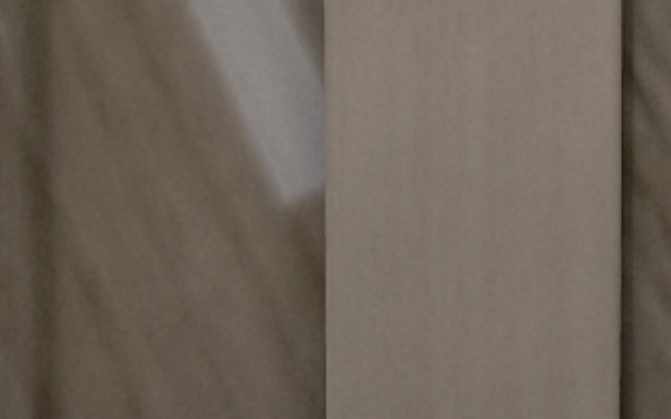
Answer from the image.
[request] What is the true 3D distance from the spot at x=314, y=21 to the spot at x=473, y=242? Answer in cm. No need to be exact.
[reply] 3 cm.
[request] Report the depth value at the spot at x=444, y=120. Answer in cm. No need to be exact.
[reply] 11 cm.
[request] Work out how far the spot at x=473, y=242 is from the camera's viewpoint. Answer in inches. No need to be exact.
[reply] 4 in.
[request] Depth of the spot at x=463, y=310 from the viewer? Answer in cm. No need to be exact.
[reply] 11 cm.
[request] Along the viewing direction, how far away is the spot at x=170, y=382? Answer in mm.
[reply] 130 mm.
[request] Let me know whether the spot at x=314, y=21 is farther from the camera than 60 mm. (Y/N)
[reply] Y.
